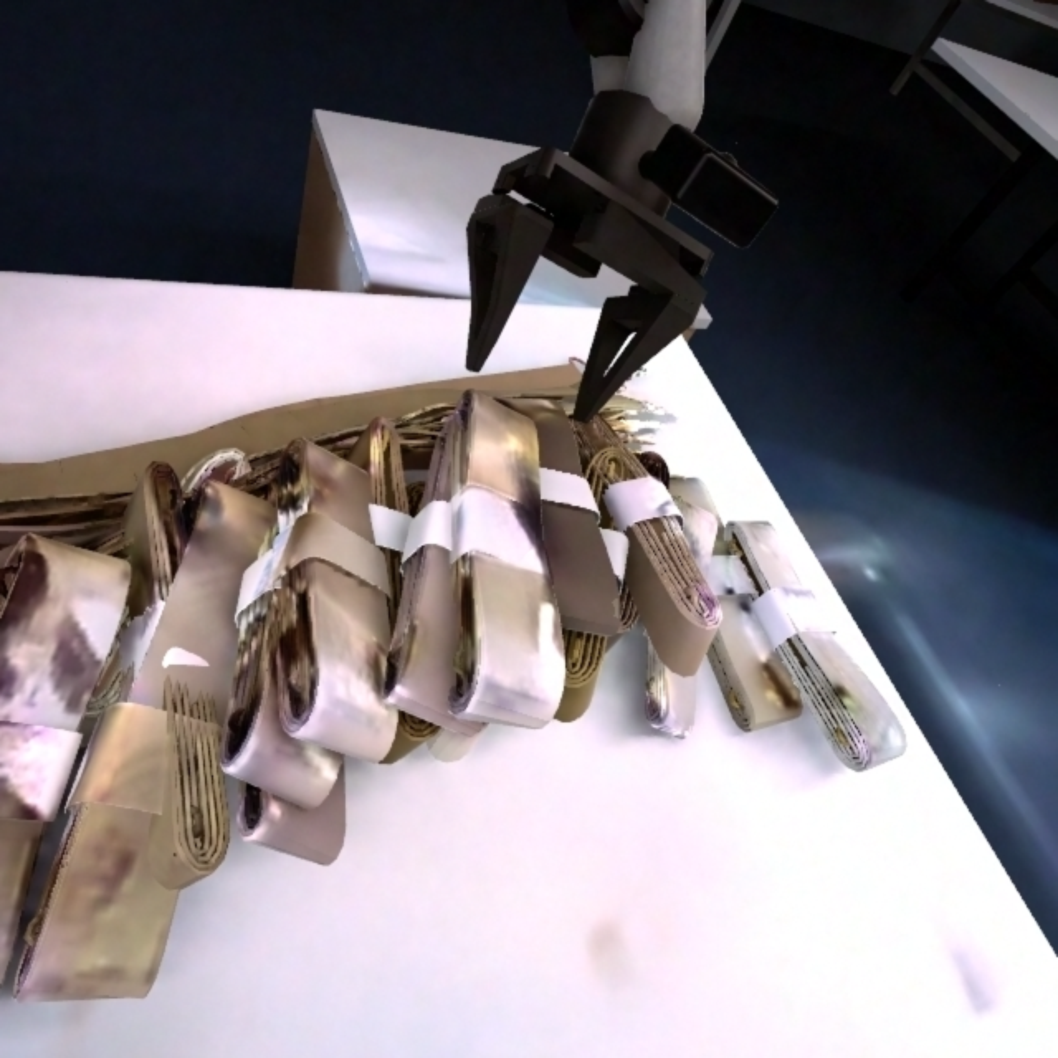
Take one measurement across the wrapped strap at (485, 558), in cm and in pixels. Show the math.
Physical size ~ 4.9 cm
Endpoints: (449, 558), (546, 559)
Apparent size = sqrt((546 - 449)**2 + (559 - 558)**2) = 97 px
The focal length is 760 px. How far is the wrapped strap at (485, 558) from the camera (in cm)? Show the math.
Depth = focal length * physical size / apparent size = 760 * 4.9 / 97 = 38.4 cm
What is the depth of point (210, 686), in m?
0.353
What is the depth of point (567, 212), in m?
0.395
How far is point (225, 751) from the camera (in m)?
0.300
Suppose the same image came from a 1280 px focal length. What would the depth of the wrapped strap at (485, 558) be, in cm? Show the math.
Depth = focal length * physical size / apparent size = 1280 * 4.9 / 97 = 64.7 cm
